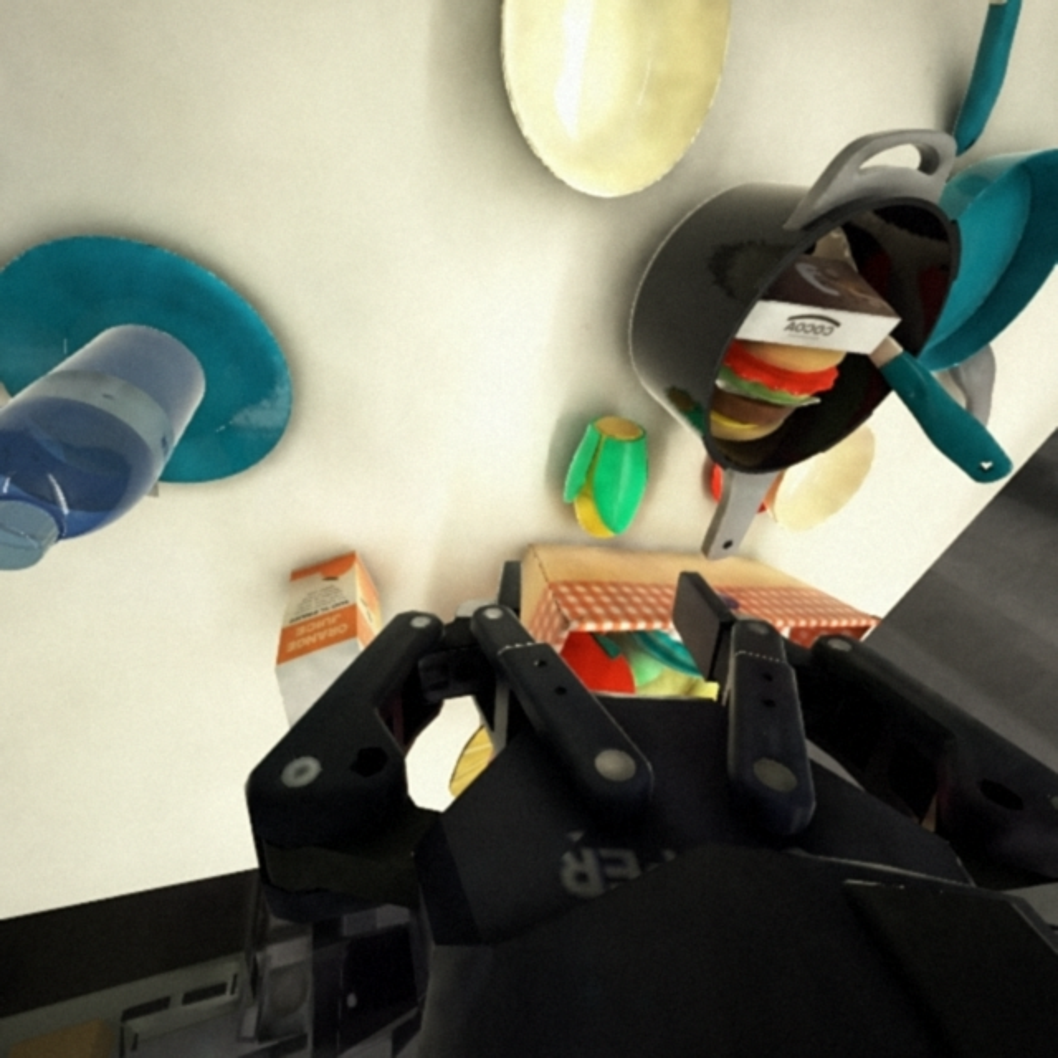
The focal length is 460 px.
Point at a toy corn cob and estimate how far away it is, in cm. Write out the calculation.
Position in the image: (622, 478)
Edge pixels: (586, 530), (630, 420)
Size in the image = √((630 - 586)² + (530 - 420)²) = 118 px
Physical size ≈ 7.0 cm
Depth = focal length · physical size / size in the image = 460 · 7.0 / 118 = 27.3 cm
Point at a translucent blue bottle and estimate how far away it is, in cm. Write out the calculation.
Position in the image: (109, 390)
Edge pixels: (37, 380), (132, 510)
Size in the image = √((132 - 37)² + (510 - 380)²) = 161 px
Physical size ≈ 4.4 cm
Depth = focal length · physical size / size in the image = 460 · 4.4 / 161 = 12.6 cm
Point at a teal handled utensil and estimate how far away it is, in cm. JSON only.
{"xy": [961, 432], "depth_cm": 20.7}
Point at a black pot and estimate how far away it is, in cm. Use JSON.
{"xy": [667, 336], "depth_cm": 20.3}
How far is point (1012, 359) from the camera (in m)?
0.36
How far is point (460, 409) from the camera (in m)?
0.25
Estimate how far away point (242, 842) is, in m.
0.41
